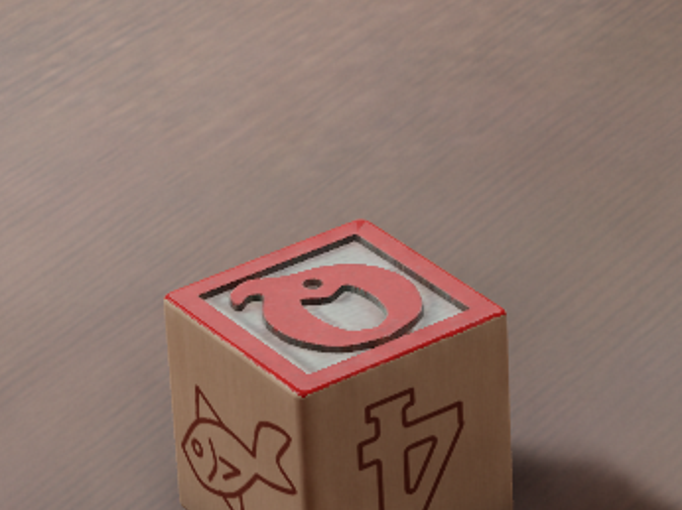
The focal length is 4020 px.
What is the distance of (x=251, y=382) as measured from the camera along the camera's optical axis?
1.512 ft

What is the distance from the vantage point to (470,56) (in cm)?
58.9

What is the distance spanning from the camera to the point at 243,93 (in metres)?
0.582

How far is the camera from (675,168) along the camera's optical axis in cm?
55.7

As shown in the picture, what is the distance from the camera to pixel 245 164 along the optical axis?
0.564m

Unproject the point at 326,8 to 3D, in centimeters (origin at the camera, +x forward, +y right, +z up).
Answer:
(60.5, -0.2, 3.7)

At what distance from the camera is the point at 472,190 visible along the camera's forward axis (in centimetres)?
55.4

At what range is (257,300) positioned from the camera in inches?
18.60

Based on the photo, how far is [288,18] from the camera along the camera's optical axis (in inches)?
23.72

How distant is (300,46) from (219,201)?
4.7cm

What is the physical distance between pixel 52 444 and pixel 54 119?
0.087 metres

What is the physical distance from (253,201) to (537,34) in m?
0.062

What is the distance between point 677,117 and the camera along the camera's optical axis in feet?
1.868

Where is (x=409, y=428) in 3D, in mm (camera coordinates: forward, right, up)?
(464, 8, -20)

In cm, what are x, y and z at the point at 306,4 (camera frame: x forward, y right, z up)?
(60.6, -0.5, 3.8)
